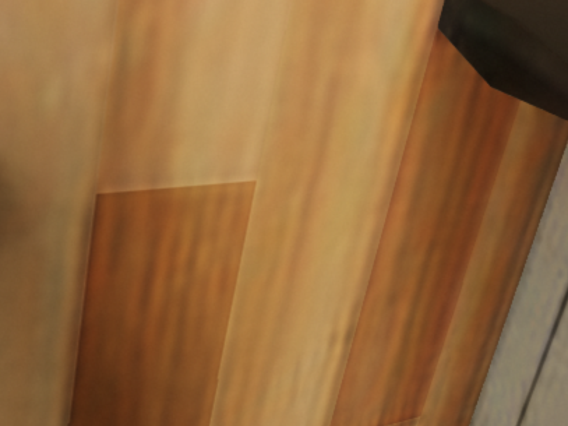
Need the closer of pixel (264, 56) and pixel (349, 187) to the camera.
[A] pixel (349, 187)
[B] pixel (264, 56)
[B]
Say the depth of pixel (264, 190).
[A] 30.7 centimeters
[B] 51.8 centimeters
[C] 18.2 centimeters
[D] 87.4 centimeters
[C]
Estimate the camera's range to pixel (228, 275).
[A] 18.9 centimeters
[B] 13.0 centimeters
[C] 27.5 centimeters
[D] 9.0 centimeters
[A]
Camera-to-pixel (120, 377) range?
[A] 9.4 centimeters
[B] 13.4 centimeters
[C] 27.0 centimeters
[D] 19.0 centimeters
[D]
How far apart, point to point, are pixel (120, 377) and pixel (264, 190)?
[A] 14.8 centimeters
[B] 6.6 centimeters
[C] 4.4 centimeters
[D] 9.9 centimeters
[C]
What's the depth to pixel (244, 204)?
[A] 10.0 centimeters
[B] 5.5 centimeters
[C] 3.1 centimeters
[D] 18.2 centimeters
[D]
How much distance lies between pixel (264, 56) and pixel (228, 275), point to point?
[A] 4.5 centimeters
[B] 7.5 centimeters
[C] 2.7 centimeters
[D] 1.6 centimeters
[A]
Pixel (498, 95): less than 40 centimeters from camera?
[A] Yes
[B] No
[A]
